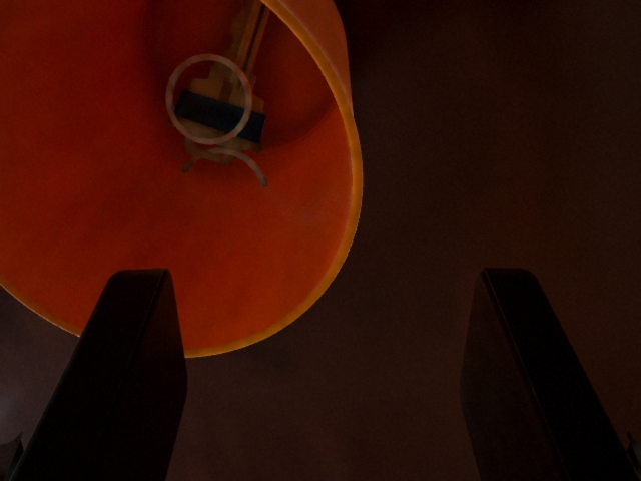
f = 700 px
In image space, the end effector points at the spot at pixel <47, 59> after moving up.
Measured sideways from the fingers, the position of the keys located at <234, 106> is 2 cm to the left.
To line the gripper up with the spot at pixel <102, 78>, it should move 5 cm to the left and 0 cm up.
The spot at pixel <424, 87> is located 12 cm from the end effector's fingertips.
